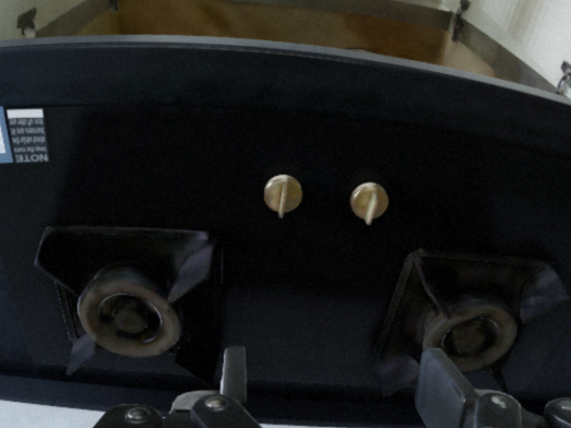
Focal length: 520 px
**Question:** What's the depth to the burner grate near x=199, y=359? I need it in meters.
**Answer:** 0.655 m, roughly.

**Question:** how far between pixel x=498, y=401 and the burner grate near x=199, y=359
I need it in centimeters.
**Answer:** It comes to 58.1 cm.

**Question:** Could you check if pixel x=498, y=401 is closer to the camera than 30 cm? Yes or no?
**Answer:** yes

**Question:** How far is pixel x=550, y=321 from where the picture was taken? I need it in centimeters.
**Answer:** I'd say 69.0 cm.

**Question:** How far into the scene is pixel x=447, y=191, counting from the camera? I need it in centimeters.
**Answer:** Pixel x=447, y=191 sits about 57.1 cm away.

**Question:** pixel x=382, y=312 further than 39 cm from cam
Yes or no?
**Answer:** yes

